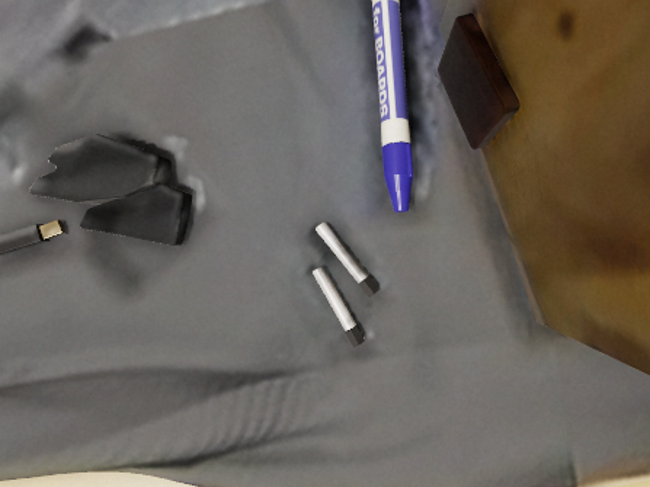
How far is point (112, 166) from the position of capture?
0.615 ft

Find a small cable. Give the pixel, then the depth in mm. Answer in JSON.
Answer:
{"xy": [12, 244], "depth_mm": 203}

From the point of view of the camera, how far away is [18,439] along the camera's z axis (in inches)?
8.04

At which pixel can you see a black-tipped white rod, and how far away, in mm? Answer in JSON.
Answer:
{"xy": [358, 337], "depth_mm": 180}

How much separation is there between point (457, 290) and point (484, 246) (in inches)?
1.04

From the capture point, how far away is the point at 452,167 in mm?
172

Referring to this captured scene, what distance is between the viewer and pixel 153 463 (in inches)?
7.55

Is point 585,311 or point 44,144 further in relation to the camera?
point 44,144

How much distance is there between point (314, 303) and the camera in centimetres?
18.8

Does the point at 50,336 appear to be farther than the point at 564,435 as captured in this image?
Yes

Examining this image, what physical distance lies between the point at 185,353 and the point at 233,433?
0.151 ft

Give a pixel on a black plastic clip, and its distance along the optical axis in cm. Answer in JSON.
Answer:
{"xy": [98, 167], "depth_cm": 18.8}

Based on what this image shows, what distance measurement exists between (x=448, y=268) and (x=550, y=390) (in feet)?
0.27

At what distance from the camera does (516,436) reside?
0.17 m

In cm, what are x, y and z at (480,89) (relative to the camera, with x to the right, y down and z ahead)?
(6.5, -6.4, 13.6)

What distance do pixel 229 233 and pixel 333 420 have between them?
0.354ft

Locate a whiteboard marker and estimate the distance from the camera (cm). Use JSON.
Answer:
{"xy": [390, 80], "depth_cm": 17.0}

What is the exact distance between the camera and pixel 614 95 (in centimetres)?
7.9

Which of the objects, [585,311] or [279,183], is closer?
[585,311]

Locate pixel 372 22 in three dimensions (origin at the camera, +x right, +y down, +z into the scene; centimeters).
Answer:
(2.7, -11.6, 18.0)

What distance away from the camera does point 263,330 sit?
0.19 m
